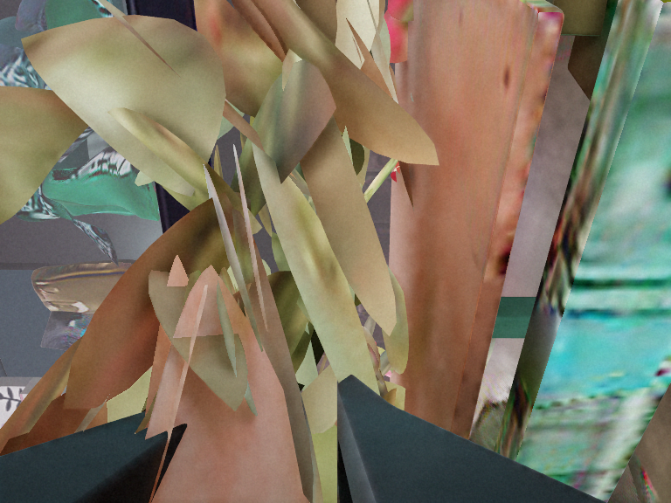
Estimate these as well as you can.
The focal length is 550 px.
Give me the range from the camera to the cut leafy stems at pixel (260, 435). The camera is 8.5 centimetres from the cut leafy stems at pixel (260, 435).
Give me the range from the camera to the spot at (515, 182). The camera is 11.1 centimetres from the spot at (515, 182).
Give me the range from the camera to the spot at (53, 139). The camera is 14.5 centimetres from the spot at (53, 139).
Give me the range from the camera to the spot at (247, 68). The camera is 16.4 centimetres from the spot at (247, 68).
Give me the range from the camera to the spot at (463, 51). The camera is 14.8 centimetres from the spot at (463, 51).
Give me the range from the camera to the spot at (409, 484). The camera is 4.7 centimetres from the spot at (409, 484).
